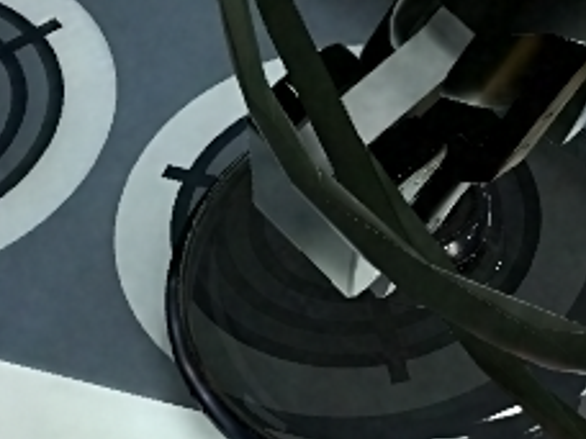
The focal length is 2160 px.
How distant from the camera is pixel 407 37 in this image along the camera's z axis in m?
0.361

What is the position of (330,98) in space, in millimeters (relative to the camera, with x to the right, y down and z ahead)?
(5, -16, 292)

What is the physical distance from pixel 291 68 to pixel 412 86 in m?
0.064

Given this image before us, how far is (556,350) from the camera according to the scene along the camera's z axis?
0.207 metres

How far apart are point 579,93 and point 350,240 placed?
217mm

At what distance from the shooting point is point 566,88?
0.381 metres

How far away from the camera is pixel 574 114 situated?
466mm

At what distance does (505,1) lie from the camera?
0.341 metres

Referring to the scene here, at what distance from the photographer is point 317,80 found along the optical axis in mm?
295

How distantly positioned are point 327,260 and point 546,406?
147mm

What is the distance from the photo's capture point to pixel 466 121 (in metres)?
0.399

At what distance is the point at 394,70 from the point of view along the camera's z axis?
36.0 cm

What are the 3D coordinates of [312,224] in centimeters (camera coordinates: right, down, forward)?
(0.3, 0.1, 38.2)

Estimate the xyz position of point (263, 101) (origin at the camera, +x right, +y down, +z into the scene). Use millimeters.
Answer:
(-4, -15, 280)

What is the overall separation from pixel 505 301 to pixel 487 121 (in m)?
0.182

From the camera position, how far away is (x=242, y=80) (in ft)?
0.939
